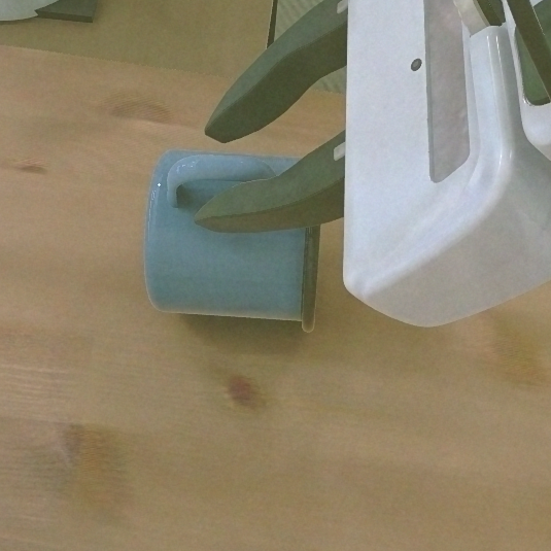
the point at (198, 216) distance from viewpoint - 0.388m
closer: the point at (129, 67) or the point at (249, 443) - the point at (249, 443)
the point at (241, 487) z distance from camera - 0.432m
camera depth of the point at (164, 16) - 0.790m
